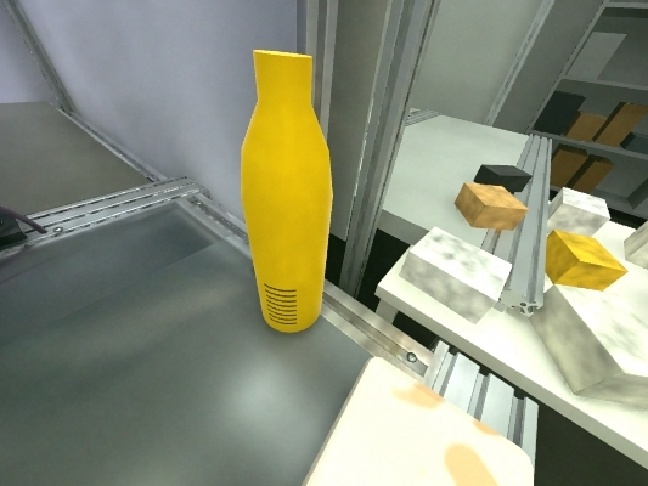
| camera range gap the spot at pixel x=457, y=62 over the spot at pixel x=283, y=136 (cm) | 101.9 |
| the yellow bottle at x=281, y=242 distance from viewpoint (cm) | 15.2 |
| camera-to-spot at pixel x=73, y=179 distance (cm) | 42.2 |
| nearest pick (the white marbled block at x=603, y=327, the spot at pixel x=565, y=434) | white marbled block at x=603, y=327 |
